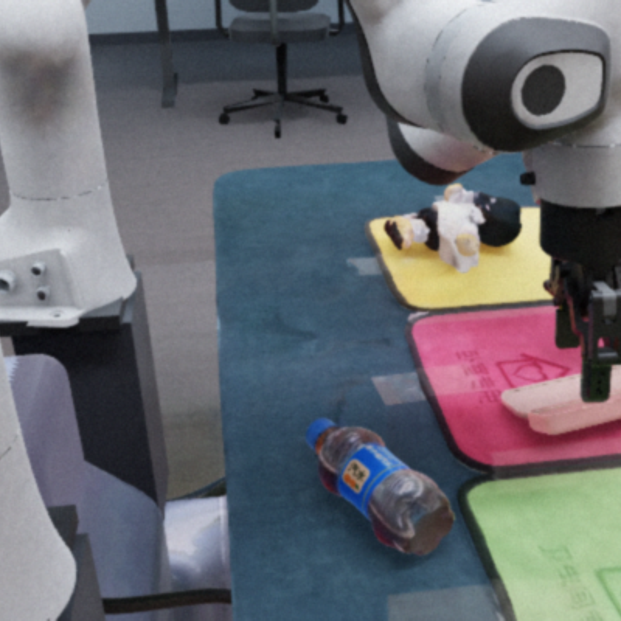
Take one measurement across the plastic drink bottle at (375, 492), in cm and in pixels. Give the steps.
Actual size ≈ 5.2 cm
Edge pixels: (359, 510), (404, 464)
Size in pixels = √((404 − 359)² + (510 − 464)²) = 64 px
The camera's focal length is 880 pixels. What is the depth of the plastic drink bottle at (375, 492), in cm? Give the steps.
Distance from the camera = focal length × actual size / size in pixels = 880 × 5.2 / 64 = 71.5 cm
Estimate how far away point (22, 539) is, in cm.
60.4
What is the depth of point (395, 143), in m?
0.914
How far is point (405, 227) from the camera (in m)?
1.147
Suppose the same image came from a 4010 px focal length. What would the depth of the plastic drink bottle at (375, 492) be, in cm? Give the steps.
Distance from the camera = focal length × actual size / size in pixels = 4010 × 5.2 / 64 = 325.8 cm
